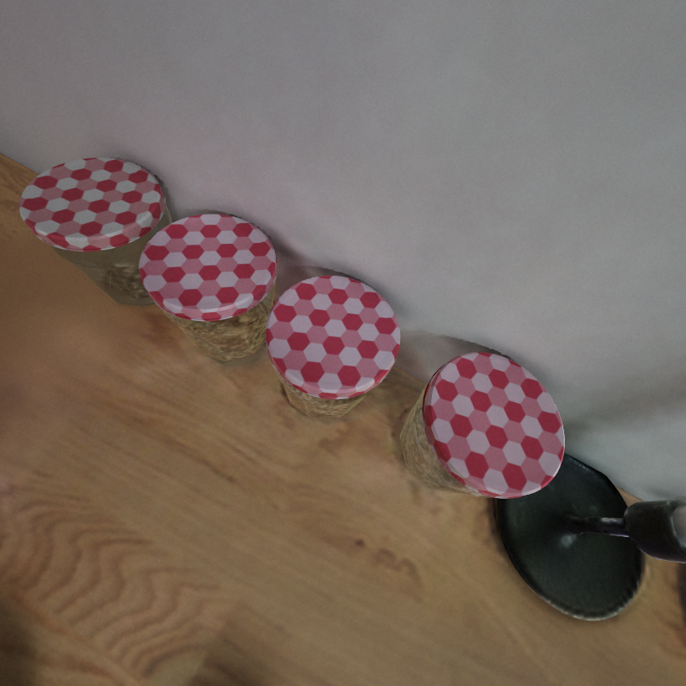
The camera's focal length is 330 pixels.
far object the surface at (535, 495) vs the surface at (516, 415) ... the surface at (535, 495)
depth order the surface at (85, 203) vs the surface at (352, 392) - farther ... the surface at (85, 203)
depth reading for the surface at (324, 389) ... 191 mm
